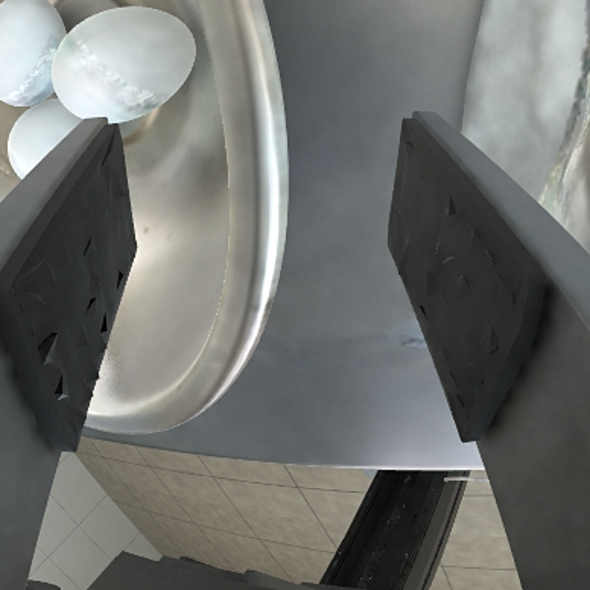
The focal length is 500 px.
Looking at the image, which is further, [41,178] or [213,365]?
[213,365]

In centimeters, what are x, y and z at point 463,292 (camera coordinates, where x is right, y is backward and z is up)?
(1.9, -5.5, 0.0)

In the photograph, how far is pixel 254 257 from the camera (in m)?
0.10

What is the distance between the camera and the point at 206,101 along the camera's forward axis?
190mm

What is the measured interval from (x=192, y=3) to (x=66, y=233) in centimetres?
15.7

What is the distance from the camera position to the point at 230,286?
108 mm

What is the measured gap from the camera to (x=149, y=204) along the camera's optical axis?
232 mm

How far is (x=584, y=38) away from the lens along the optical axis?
0.377ft

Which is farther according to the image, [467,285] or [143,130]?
[143,130]

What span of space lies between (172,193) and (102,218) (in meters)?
0.17

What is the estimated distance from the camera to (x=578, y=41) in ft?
0.38

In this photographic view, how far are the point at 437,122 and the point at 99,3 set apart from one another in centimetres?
18.5

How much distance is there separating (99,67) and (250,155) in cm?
9.2

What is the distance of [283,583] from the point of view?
46.6cm

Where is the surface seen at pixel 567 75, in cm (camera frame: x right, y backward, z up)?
(8.1, -12.2, 6.1)

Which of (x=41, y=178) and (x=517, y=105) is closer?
(x=41, y=178)

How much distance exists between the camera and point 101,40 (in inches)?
5.56
